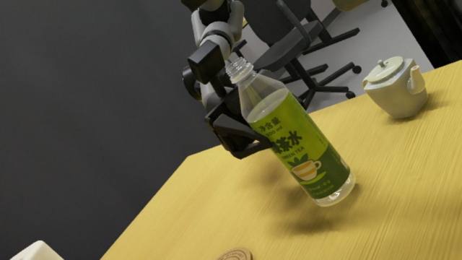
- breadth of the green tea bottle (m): 0.06
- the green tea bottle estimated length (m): 0.22
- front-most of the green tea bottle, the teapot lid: green tea bottle
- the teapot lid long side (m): 0.06
